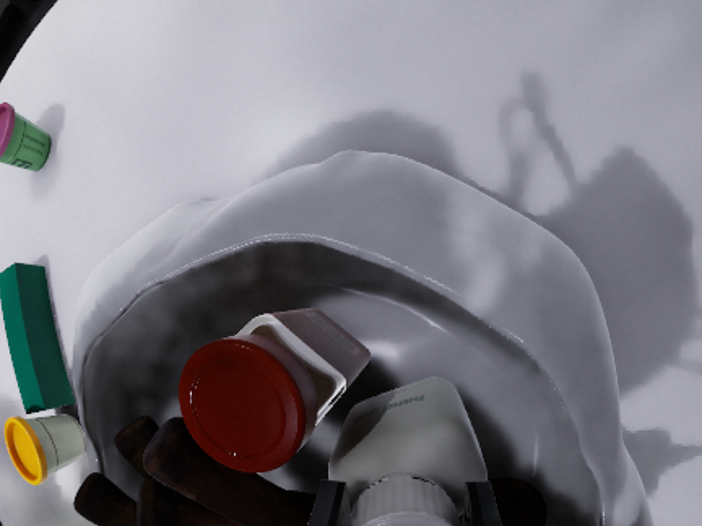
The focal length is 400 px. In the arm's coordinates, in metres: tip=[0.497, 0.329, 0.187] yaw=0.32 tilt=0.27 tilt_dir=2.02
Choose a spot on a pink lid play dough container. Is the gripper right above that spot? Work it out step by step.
Pink lid play dough container: pixel (23, 146)
Where the gripper would land: (414, 413)
Error right in the picture ≈ -0.310 m
Error up in the picture ≈ 0.159 m
Picture right, in the arm's axes = (cos(yaw), sin(yaw)) = (cos(0.32), sin(0.32)) = (0.949, 0.315)
Picture up, in the arm's axes = (-sin(yaw), cos(yaw)) = (-0.315, 0.949)
Move = error right × picture right + error up × picture up = -0.310 × (0.949, 0.315) + 0.159 × (-0.315, 0.949) = (-0.344, 0.053) m
Goal = tip + move = (0.497, 0.329) + (-0.344, 0.053) = (0.153, 0.382) m
Length of the move = √((-0.344)² + 0.053²) = 0.348 m
Lined up (within 0.02 m)? 0.348 ≥ 0.02, so no
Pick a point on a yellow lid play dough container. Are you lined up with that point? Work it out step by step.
Yellow lid play dough container: pixel (64, 437)
Where the gripper would land: (414, 413)
Error right in the picture ≈ -0.251 m
Error up in the picture ≈ -0.058 m
Picture right, in the arm's axes = (cos(yaw), sin(yaw)) = (cos(0.32), sin(0.32)) = (0.949, 0.315)
Picture up, in the arm's axes = (-sin(yaw), cos(yaw)) = (-0.315, 0.949)
Move = error right × picture right + error up × picture up = -0.251 × (0.949, 0.315) + (-0.058) × (-0.315, 0.949) = (-0.220, -0.134) m
Goal = tip + move = (0.497, 0.329) + (-0.220, -0.134) = (0.277, 0.195) m
Length of the move = √((-0.220)² + (-0.134)²) = 0.258 m
Lined up (within 0.02 m)? 0.258 ≥ 0.02, so no
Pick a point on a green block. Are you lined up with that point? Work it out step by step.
Green block: pixel (28, 320)
Where the gripper would land: (414, 413)
Error right in the picture ≈ -0.281 m
Error up in the picture ≈ 0.026 m
Picture right, in the arm's axes = (cos(yaw), sin(yaw)) = (cos(0.32), sin(0.32)) = (0.949, 0.315)
Picture up, in the arm's axes = (-sin(yaw), cos(yaw)) = (-0.315, 0.949)
Move = error right × picture right + error up × picture up = -0.281 × (0.949, 0.315) + 0.026 × (-0.315, 0.949) = (-0.275, -0.064) m
Goal = tip + move = (0.497, 0.329) + (-0.275, -0.064) = (0.222, 0.265) m
Length of the move = √((-0.275)² + (-0.064)²) = 0.282 m
Lined up (within 0.02 m)? 0.282 ≥ 0.02, so no
